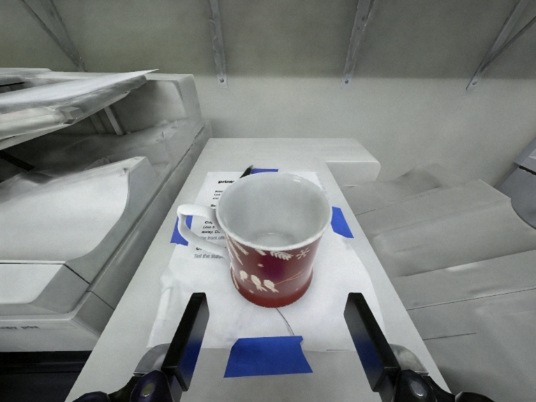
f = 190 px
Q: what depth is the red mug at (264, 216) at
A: About 217 millimeters
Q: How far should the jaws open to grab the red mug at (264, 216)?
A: About 113 millimeters
